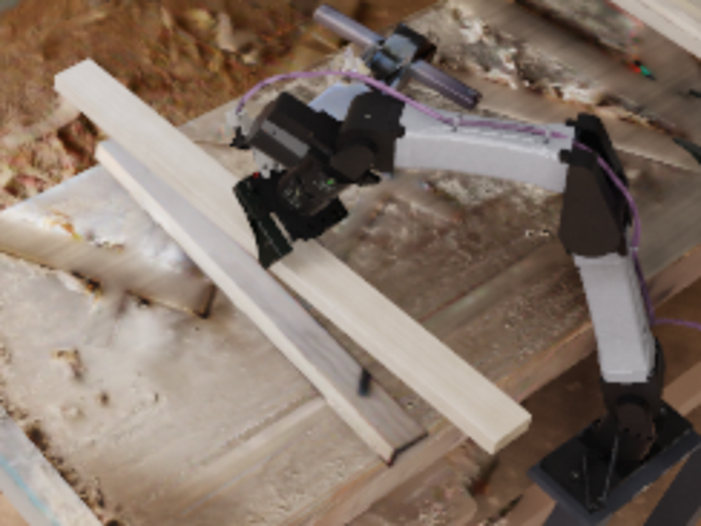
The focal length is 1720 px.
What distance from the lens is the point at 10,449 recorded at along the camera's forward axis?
1887mm

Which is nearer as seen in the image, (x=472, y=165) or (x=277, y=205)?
(x=472, y=165)

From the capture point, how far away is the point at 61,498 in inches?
73.34

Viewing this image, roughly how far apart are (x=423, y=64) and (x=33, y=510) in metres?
0.949

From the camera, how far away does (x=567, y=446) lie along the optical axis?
83.52 inches

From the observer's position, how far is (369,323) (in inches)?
79.07

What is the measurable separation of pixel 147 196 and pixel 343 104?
0.345m

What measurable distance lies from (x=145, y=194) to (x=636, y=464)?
67.8cm

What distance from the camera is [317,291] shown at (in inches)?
79.95

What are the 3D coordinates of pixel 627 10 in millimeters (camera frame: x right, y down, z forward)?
(430, -398, 2788)

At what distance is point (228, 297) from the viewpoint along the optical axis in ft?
7.063

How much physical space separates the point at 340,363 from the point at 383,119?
35.3 cm

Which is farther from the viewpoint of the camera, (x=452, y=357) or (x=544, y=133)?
(x=452, y=357)

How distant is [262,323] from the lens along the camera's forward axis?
6.951 feet

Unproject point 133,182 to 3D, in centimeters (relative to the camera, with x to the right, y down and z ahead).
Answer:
(-27.8, -10.3, 221.4)

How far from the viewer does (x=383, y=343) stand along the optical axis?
199.0 cm

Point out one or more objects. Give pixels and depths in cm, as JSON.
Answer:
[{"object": "pale wood plank", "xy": [349, 300], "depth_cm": 202.9}, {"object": "hand plane", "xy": [403, 56], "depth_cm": 247.1}]

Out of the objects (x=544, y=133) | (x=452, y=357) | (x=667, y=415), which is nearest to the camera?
(x=544, y=133)
